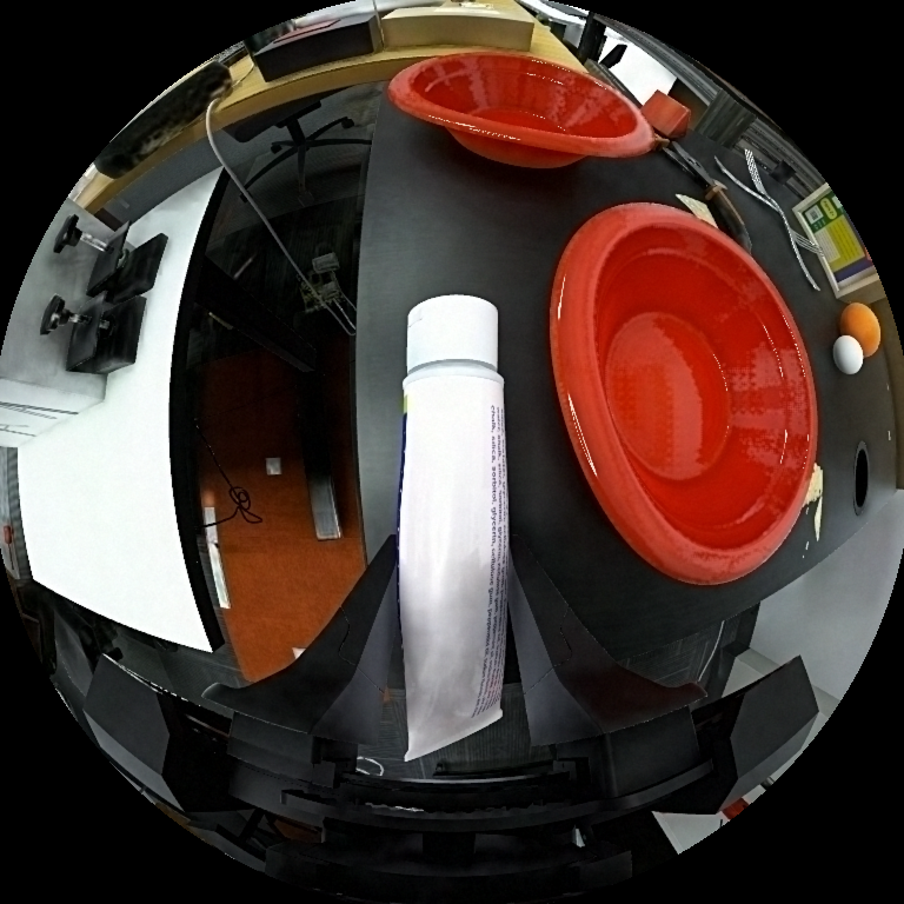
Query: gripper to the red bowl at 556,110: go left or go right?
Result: Right
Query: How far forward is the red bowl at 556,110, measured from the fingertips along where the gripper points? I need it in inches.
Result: About 8.1in
